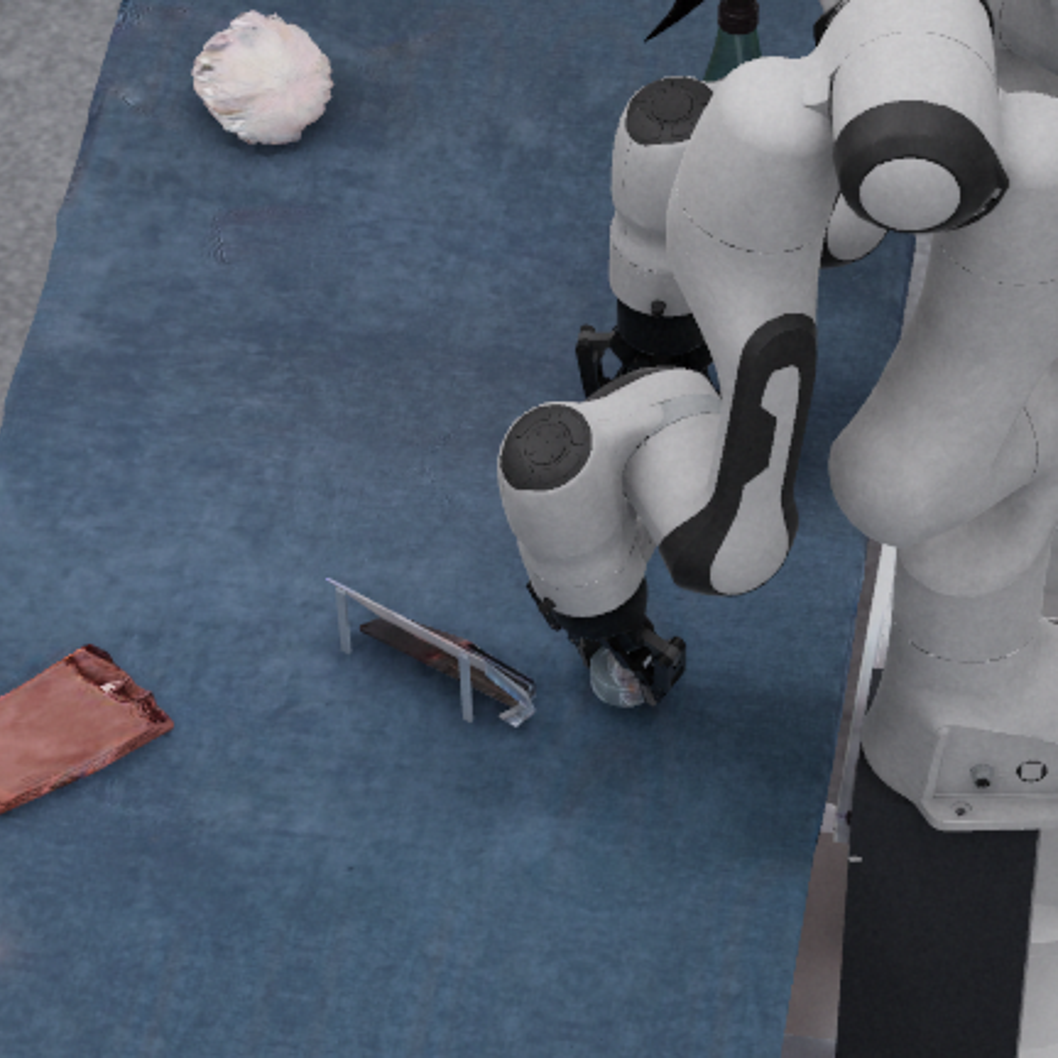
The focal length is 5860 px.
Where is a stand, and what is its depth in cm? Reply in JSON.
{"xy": [459, 650], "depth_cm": 444.4}
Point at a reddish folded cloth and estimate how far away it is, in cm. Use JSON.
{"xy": [79, 694], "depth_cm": 450.7}
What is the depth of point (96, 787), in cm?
445.5
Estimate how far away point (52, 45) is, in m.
6.262
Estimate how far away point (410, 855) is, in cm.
439.1
